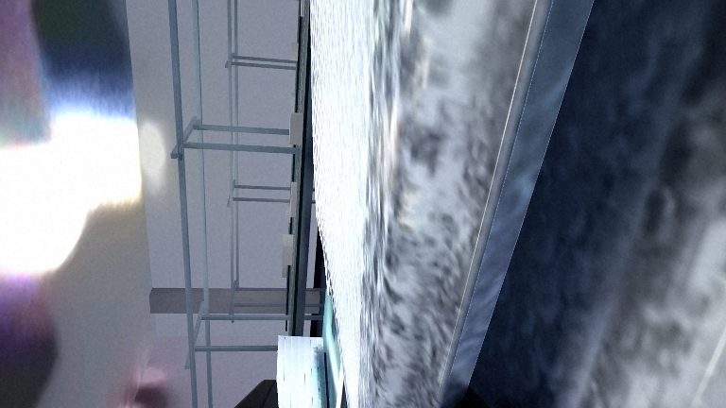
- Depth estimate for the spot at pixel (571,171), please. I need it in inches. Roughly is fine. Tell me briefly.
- Around 3 inches.
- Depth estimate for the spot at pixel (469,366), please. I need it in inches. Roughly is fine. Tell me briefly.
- Around 3 inches.
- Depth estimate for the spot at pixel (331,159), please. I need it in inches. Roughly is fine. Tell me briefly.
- Around 7 inches.
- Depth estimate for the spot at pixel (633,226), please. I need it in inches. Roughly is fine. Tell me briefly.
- Around 3 inches.
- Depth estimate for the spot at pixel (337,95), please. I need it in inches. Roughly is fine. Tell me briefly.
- Around 5 inches.
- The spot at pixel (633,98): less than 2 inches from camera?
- no
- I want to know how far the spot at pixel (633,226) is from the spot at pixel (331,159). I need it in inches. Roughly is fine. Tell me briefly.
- roughly 5 inches
